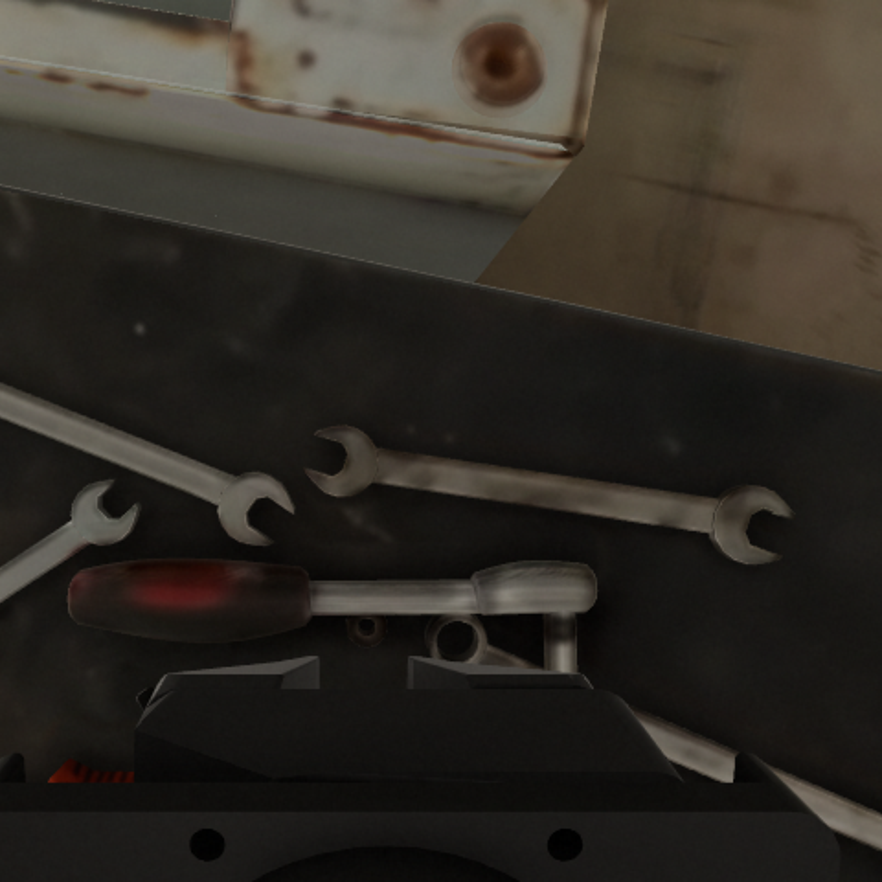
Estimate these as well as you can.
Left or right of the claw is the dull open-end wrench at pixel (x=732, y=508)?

Right.

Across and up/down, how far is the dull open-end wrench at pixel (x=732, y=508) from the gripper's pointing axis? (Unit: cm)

Right by 10.5 centimeters and up by 3.5 centimeters.

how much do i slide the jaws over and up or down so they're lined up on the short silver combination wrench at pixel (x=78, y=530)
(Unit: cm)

Left by 8.0 centimeters and up by 2.9 centimeters.

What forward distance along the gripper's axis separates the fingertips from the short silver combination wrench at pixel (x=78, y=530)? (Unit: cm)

3.5 centimeters.

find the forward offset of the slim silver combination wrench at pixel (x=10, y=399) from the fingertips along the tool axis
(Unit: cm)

4.1 centimeters.

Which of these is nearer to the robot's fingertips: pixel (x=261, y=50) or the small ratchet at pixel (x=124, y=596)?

The small ratchet.

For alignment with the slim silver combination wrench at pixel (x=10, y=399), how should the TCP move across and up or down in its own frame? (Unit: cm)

Left by 9.9 centimeters and up by 6.5 centimeters.

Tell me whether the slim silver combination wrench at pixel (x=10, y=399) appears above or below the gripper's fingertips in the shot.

Above.

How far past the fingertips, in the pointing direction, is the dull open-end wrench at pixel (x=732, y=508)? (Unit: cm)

3.5 centimeters.

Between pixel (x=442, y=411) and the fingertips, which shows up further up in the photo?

Pixel (x=442, y=411).

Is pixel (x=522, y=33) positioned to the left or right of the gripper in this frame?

Right.

